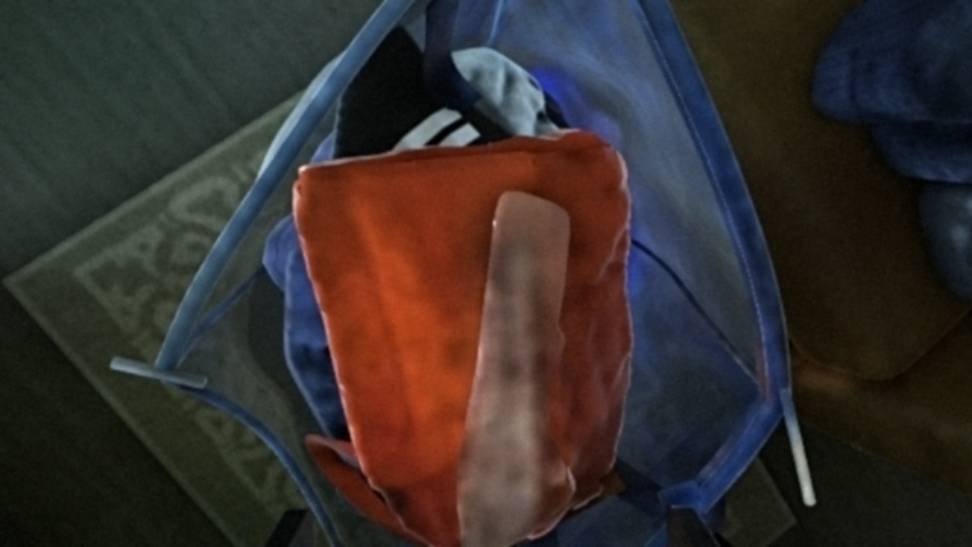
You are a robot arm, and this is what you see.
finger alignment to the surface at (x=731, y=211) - right: 4.8 inches / up: 2.7 inches
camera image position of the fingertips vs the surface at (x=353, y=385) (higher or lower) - lower
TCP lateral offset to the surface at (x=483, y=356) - left: 0.1 inches
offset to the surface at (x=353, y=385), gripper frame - left: 2.9 inches / down: 1.0 inches / forward: 6.6 inches
